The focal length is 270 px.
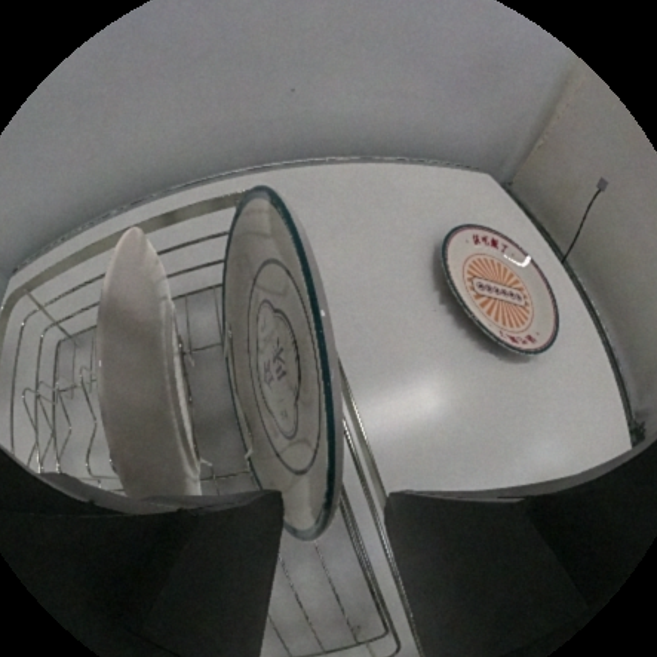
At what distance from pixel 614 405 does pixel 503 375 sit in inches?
12.27

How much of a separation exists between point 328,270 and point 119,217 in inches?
14.55

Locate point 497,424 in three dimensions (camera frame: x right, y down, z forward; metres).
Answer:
(0.183, 0.100, 0.231)

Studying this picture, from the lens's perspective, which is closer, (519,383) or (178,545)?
(178,545)

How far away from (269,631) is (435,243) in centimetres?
49.0

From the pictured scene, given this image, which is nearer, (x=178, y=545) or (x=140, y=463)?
(x=178, y=545)

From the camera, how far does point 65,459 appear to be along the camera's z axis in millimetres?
163

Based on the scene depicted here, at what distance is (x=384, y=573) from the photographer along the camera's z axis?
16.1 centimetres

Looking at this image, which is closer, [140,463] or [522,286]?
[140,463]

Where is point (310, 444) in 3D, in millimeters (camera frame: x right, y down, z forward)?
(-7, 49, 105)

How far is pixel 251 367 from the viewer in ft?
0.62

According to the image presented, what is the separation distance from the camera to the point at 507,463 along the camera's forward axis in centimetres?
21.3

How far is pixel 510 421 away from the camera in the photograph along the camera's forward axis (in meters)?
0.23

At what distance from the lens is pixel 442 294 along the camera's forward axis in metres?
0.29

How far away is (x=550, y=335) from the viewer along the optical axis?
265 millimetres

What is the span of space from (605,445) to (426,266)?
0.42 meters

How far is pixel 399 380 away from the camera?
24.4 cm

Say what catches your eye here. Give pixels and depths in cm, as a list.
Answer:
- teal rimmed plate [481,267]: 31.9 cm
- silver wire dish rack [190,212]: 17.5 cm
